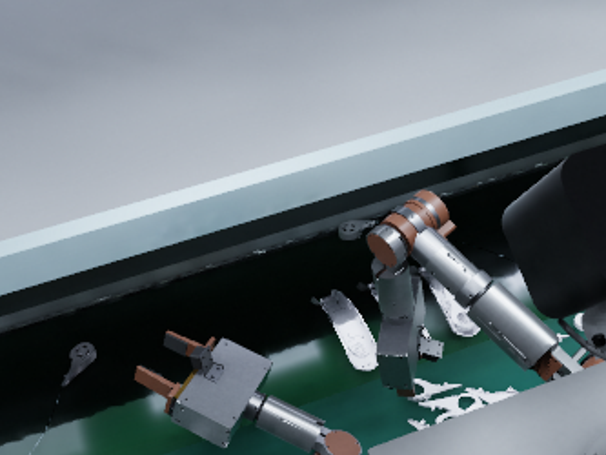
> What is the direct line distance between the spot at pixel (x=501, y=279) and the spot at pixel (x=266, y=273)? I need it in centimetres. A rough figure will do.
45 centimetres
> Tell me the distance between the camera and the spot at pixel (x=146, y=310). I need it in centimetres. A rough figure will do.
147 centimetres
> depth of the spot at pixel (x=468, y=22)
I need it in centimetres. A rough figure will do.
125 centimetres
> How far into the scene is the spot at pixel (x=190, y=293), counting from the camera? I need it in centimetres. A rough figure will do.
150 centimetres
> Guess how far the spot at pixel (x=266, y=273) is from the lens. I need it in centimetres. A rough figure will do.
153 centimetres
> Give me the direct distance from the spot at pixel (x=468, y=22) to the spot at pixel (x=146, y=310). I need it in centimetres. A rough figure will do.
77 centimetres
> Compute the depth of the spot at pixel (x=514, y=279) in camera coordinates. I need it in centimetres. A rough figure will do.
146 centimetres
